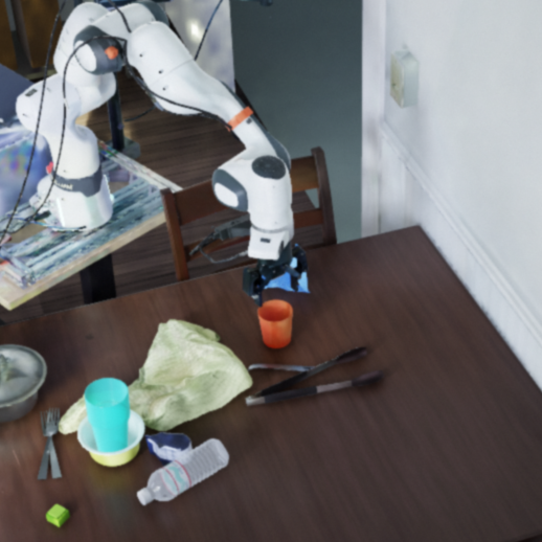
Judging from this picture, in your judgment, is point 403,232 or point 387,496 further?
point 403,232

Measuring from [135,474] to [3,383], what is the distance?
0.348m

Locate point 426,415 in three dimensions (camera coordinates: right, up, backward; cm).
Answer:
(32.2, -30.0, -270.7)

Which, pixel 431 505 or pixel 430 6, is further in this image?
pixel 430 6

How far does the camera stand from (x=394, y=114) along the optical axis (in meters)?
3.275

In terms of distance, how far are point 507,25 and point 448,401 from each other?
775 millimetres

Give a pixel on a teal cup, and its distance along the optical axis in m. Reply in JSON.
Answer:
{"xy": [99, 403], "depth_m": 2.625}

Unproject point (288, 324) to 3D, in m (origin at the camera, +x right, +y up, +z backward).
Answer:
(0.038, -0.118, -2.859)

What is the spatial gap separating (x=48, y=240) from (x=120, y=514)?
0.880 metres

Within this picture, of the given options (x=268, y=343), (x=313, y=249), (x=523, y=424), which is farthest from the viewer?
(x=313, y=249)

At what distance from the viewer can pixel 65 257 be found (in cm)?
314.9

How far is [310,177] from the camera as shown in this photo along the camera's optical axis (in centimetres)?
316.2

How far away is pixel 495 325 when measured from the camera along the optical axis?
293.0 cm

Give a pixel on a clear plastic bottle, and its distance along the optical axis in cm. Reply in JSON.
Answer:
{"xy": [185, 473], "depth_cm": 253.5}

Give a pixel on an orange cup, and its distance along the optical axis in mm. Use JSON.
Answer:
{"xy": [271, 316], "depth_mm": 2916}

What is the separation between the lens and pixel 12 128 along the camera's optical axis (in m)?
3.192

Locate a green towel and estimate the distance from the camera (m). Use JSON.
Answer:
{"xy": [173, 384], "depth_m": 2.761}

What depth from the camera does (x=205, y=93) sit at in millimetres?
2671

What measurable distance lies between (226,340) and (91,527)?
59.1 centimetres

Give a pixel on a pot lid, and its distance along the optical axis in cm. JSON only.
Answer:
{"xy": [21, 376], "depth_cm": 272.9}

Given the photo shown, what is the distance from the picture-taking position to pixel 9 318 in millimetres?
4200

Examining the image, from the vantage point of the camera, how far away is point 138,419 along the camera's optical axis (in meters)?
2.657
